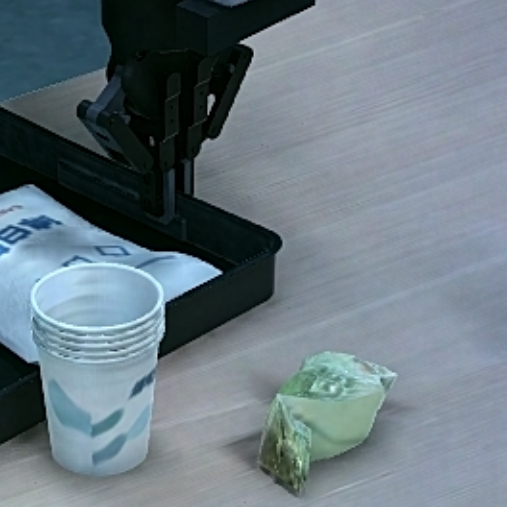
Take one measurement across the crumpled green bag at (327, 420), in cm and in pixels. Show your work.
Physical span ≈ 5.4 cm
Edges: (278, 391), (362, 441)
Span in pixels = sqrt((362 - 278)^2 + (441 - 391)^2) = 98 px
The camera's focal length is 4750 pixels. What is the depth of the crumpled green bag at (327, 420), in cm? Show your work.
Distance = focal length * physical span / span in pixels = 4750 * 5.4 / 98 = 261.7 cm
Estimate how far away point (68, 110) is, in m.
3.004
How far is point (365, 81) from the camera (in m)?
3.017
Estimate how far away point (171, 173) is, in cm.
282.5
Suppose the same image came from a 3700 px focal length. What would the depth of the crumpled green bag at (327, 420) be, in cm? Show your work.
Distance = focal length * physical span / span in pixels = 3700 * 5.4 / 98 = 203.9 cm
